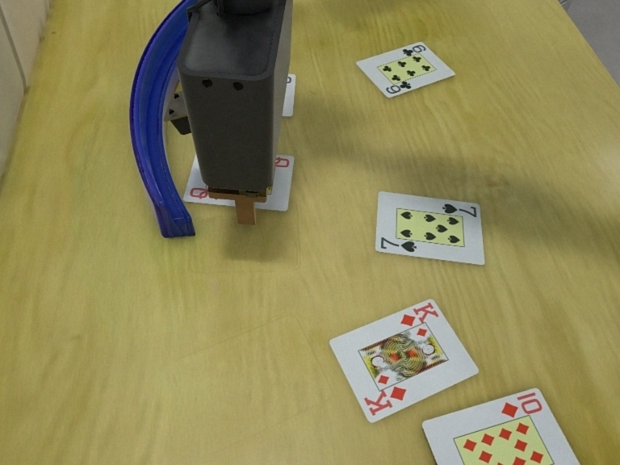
Question: depth check: point (507, 249) beyond point (248, 72)?
A. No
B. Yes
Answer: B

Question: depth check: point (310, 341) beyond point (590, 190)?
A. Yes
B. No
Answer: B

Question: depth check: point (574, 83) beyond point (597, 450)?
A. Yes
B. No
Answer: A

Question: what's the real distance point (310, 341) to point (507, 249)
A. 17.9 centimeters
B. 12.0 centimeters
Answer: A

